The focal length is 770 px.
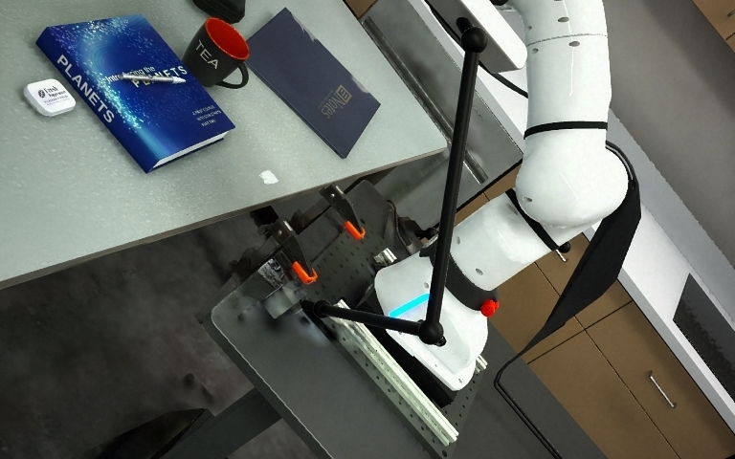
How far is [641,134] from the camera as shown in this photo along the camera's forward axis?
2520 mm

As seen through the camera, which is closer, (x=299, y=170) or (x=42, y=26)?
(x=42, y=26)

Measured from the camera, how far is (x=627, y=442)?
2.058m

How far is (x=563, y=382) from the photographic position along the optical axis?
82.95 inches

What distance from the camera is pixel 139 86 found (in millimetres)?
1108

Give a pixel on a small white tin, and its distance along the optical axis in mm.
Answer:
(48,95), 993 mm

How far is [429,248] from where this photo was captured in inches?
45.40

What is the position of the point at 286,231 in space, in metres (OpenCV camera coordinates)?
(-0.120, 0.004, 1.142)

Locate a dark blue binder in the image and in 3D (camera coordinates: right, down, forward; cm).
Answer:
(285,66), at (-16.2, -32.3, 152.1)

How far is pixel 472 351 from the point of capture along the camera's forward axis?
116.0cm

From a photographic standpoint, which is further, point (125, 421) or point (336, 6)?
point (336, 6)

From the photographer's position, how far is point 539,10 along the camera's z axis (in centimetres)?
102.0

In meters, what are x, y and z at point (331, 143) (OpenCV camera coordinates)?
(-0.070, -0.166, 1.491)

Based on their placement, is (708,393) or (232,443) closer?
(232,443)

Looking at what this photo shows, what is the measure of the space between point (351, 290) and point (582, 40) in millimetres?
508

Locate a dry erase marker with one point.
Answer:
(142,78)

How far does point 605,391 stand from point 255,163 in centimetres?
126.3

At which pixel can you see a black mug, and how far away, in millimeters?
[210, 42], 1235 millimeters

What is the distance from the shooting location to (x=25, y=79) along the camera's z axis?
1001 millimetres

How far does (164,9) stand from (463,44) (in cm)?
81.2

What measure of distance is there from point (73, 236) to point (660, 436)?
1663 mm
